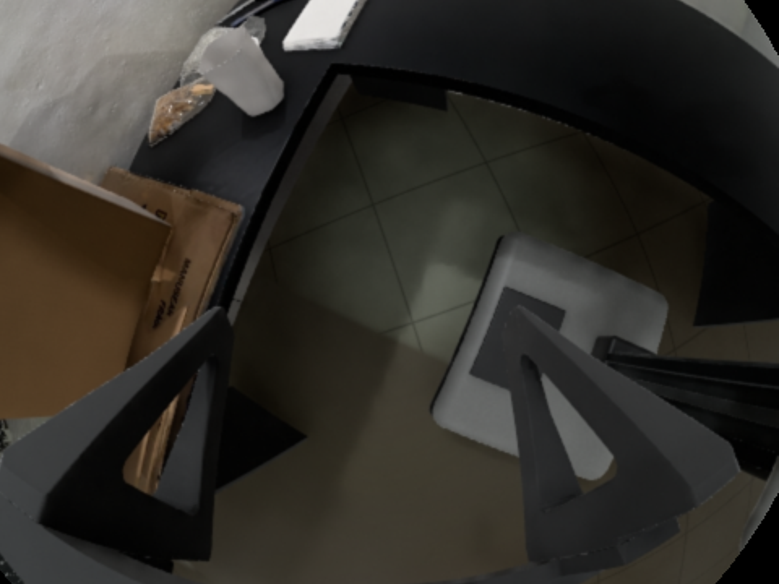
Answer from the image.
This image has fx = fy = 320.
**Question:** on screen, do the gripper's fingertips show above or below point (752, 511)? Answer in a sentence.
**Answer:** The gripper's fingertips appear above point (752, 511) in the picture.

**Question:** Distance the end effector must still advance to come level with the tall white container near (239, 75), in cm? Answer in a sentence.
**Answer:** In the pointing direction, the distance still to close between the jaws and the tall white container near (239, 75) is 31.6 cm.

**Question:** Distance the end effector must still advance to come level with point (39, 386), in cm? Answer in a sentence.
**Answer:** In the pointing direction, the distance still to close between the jaws and point (39, 386) is 2.9 cm.

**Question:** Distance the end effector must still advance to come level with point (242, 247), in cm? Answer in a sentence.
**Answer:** In the pointing direction, the distance still to close between the jaws and point (242, 247) is 23.1 cm.

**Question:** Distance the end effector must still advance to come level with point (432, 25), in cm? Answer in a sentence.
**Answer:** In the pointing direction, the distance still to close between the jaws and point (432, 25) is 40.6 cm.

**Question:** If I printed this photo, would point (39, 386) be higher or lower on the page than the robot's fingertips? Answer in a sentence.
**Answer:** Point (39, 386) is lower in the photo.

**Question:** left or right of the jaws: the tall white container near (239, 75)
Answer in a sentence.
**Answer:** Compared with the jaws, the tall white container near (239, 75) is off to the left.

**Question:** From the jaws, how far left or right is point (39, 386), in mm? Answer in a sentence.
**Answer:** The sideways correction needed to align the end effector with point (39, 386) is 397 mm left.

